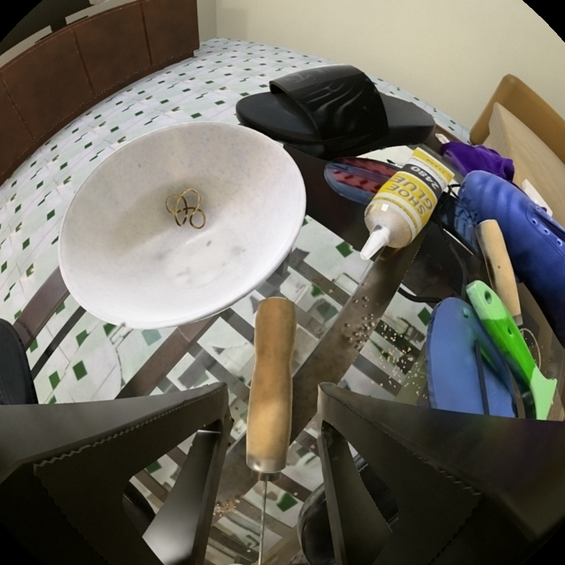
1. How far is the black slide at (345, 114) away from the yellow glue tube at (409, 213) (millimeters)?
102 mm.
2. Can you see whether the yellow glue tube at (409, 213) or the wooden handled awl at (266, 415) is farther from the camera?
The yellow glue tube.
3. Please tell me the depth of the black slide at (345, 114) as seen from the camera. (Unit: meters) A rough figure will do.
0.17 m.
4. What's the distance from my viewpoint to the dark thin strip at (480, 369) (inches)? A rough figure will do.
5 in.
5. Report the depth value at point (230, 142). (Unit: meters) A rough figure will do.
0.13 m.
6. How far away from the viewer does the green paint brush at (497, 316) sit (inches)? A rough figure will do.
5 in.
